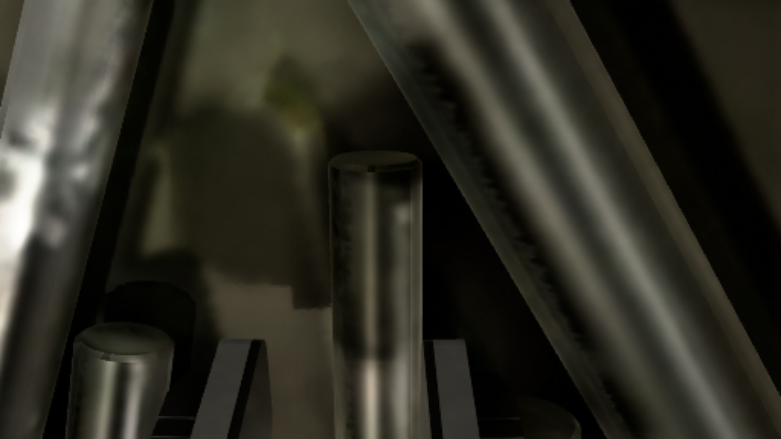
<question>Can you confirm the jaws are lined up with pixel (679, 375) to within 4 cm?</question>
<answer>No</answer>
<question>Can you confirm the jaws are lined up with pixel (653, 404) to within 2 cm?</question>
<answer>No</answer>
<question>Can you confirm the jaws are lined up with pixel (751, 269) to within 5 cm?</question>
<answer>No</answer>
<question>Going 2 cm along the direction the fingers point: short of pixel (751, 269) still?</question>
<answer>Yes</answer>
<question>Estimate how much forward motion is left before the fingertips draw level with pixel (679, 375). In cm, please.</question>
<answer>The forward offset of pixel (679, 375) from the gripper's fingertips along the gripper's axis is 0.6 cm.</answer>
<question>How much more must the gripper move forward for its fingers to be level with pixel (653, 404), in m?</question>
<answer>Ignoring sideways offset, pixel (653, 404) is ahead of the fingertips along the approach axis by 0.005 m.</answer>
